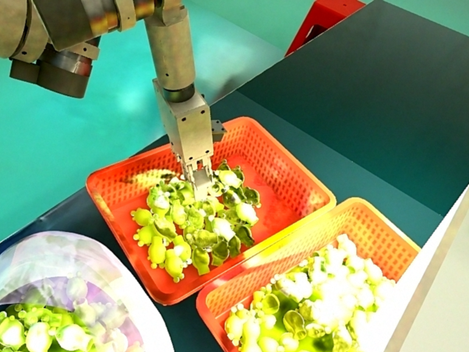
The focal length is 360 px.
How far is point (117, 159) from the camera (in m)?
1.803
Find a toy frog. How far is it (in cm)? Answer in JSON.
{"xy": [38, 330], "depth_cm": 46.6}
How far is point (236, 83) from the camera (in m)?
2.310
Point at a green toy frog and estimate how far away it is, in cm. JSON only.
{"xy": [227, 232], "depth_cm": 65.9}
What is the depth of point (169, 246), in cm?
68.3
